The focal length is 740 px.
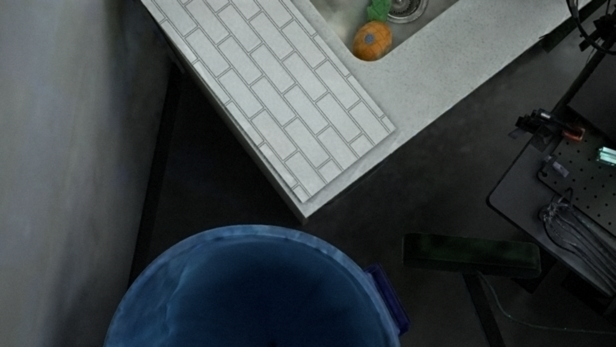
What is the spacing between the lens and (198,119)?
2.25m

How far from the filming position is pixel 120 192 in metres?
1.80

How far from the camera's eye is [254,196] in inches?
87.37

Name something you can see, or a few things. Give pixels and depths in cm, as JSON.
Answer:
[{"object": "white tile pattern mat", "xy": [264, 52], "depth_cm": 136.7}]

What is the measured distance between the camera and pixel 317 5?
154.1 centimetres

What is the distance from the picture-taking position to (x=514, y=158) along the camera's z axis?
2232mm

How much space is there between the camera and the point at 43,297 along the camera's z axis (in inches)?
54.97

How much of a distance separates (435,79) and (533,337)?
1116mm

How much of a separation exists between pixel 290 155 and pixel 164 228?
972mm

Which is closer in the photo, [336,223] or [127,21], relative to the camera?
[127,21]

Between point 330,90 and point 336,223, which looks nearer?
point 330,90

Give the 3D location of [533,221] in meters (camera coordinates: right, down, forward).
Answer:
(0.433, 0.092, 1.420)

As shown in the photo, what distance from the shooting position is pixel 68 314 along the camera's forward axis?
5.129ft

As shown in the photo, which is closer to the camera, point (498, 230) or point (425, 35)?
point (425, 35)

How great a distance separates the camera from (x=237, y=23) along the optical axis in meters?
1.37

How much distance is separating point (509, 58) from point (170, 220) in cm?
120.3

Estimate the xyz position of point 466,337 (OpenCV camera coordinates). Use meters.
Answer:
(0.465, 0.481, 2.164)

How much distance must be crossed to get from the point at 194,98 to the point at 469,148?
0.85 meters
